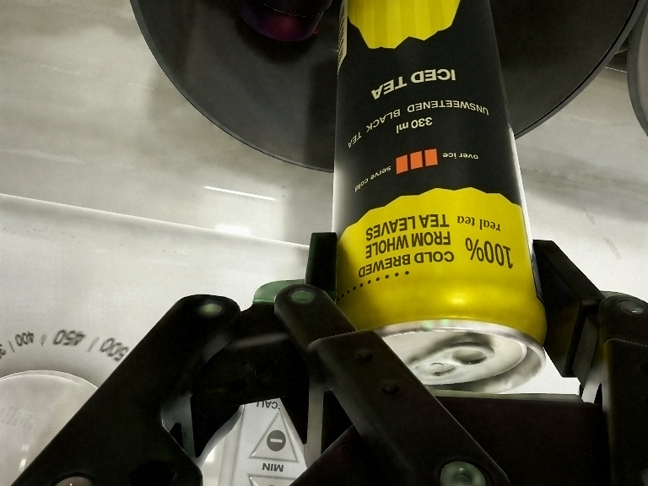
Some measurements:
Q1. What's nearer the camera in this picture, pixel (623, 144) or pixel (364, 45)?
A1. pixel (364, 45)

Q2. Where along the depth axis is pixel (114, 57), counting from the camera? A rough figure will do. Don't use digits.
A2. twenty-nine centimetres

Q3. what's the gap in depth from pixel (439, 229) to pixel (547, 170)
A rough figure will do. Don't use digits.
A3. twenty centimetres

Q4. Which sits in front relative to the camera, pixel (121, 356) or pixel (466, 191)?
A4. pixel (466, 191)

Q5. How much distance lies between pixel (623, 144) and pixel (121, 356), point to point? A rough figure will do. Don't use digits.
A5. thirty centimetres

